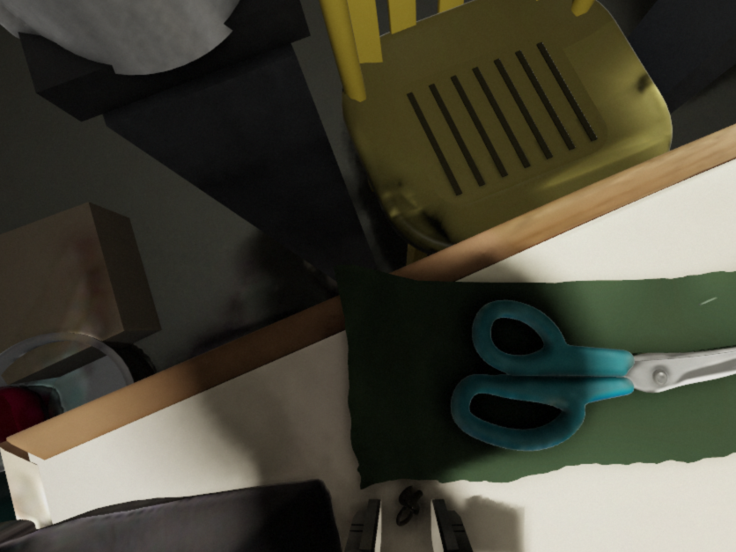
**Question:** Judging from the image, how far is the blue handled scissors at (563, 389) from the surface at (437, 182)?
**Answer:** 432 millimeters

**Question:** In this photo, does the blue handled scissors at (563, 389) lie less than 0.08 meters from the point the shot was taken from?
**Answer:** no

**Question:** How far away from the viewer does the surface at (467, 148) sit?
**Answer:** 504 millimeters

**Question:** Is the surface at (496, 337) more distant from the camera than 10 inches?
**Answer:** no

